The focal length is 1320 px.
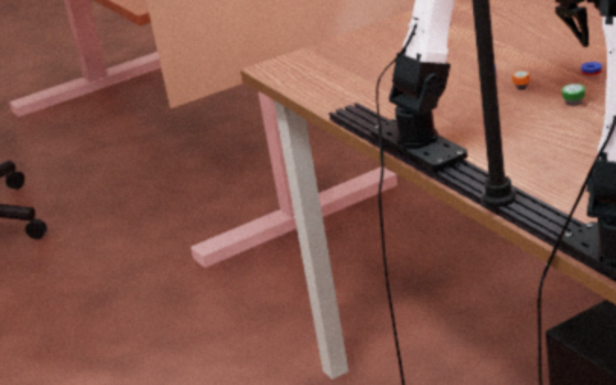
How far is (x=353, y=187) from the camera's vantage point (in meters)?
3.694

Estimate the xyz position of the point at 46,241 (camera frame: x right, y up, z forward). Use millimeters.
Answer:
(-730, -137, 3770)

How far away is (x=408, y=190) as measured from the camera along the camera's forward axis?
145.80 inches

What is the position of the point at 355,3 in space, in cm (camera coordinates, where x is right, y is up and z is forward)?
(9.9, 39.3, 276.9)

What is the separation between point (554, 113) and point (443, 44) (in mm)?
280

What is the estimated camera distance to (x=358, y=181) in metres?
3.722

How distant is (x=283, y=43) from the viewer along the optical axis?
2.716 metres

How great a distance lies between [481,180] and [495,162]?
107 millimetres

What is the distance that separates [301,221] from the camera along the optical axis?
9.152 feet

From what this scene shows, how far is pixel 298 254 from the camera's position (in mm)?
3482

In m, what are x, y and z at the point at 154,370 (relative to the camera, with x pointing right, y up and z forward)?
(-0.356, -0.414, 3.111)

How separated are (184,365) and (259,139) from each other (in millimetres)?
1203

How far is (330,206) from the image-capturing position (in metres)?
3.646

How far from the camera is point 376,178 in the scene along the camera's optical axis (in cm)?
372.2

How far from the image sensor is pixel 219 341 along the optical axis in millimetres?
3175
